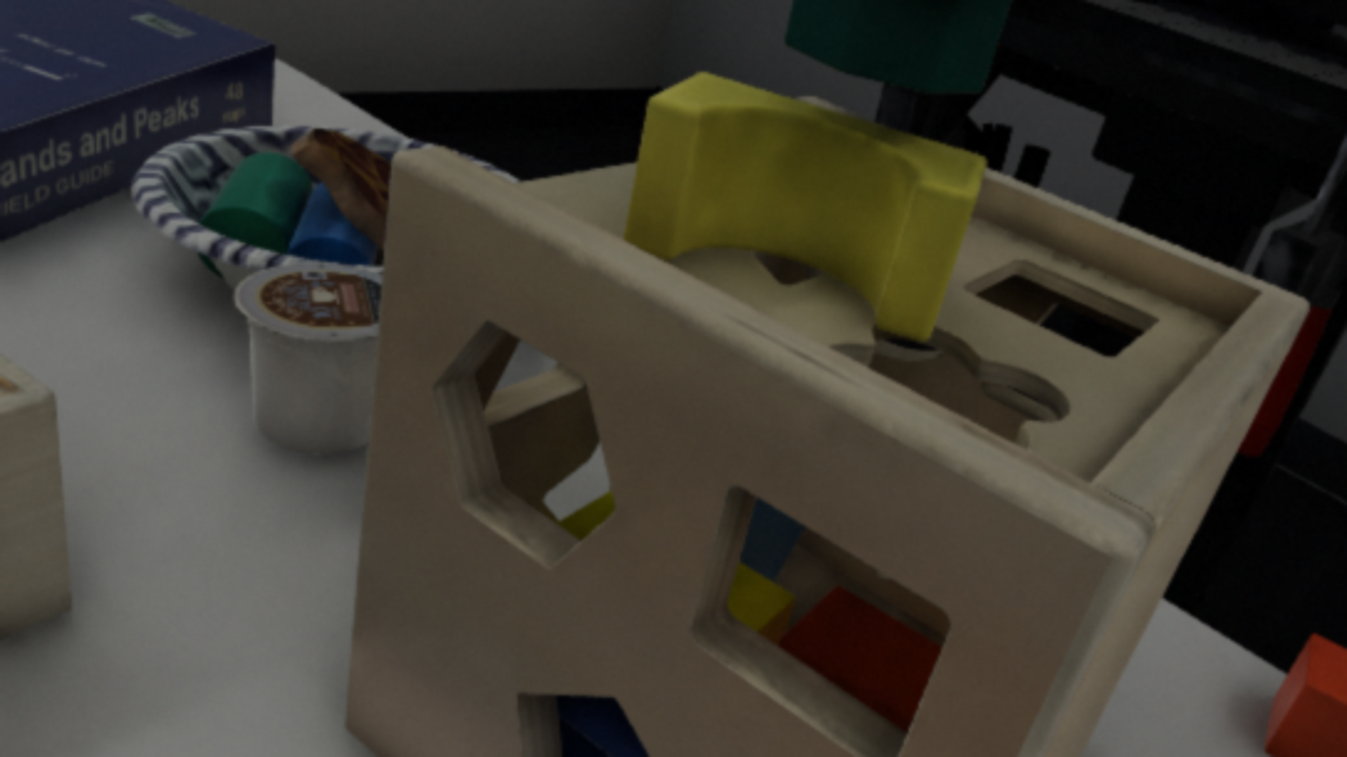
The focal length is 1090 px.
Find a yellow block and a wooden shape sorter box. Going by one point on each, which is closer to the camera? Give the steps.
Yellow block: pixel (845, 174), depth ≈ 20.7 cm
Wooden shape sorter box: pixel (1006, 555), depth ≈ 14.2 cm
Comparison: 14.2 < 20.7
Closer: wooden shape sorter box
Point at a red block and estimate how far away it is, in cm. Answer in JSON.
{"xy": [1345, 718], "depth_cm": 30.6}
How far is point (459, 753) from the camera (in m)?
0.227
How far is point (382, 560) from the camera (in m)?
0.223
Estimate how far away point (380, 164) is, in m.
0.429
